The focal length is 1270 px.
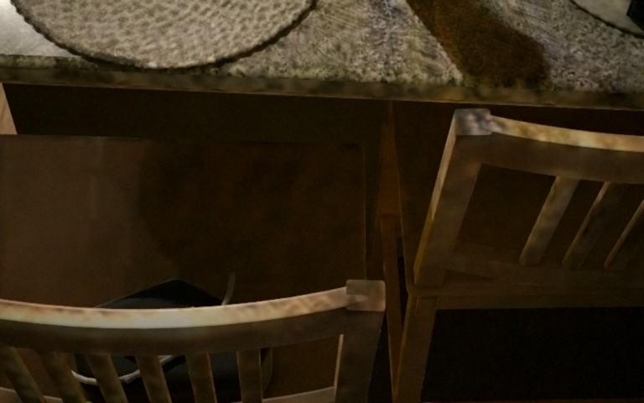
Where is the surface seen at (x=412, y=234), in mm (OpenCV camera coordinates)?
(111, 41, 1570)

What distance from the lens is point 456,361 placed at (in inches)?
87.66

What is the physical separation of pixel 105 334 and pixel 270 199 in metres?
0.542

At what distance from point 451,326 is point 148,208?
2.765ft

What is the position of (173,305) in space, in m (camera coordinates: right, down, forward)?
(-0.161, 0.112, 1.382)

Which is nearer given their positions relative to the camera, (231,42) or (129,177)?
(231,42)

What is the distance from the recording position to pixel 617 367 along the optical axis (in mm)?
2230

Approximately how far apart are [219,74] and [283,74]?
0.222ft

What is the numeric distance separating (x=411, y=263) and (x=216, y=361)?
0.313m

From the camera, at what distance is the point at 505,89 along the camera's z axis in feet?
4.387

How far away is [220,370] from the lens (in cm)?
134.3

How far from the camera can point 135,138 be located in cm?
163.6

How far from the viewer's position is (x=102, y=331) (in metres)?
1.070

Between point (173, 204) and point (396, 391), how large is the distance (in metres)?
0.435

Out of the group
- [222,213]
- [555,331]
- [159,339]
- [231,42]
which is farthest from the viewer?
[555,331]

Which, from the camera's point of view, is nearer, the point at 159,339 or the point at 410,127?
the point at 159,339

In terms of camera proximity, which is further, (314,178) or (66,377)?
(314,178)

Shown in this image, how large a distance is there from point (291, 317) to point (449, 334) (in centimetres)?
121.0

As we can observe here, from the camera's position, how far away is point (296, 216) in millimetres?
1580

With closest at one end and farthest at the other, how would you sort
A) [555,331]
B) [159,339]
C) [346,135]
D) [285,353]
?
1. [159,339]
2. [285,353]
3. [346,135]
4. [555,331]

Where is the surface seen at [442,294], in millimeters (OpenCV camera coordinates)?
(146, 112, 1543)

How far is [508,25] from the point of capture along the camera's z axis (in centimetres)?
137.6

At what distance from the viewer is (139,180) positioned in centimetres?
160.1
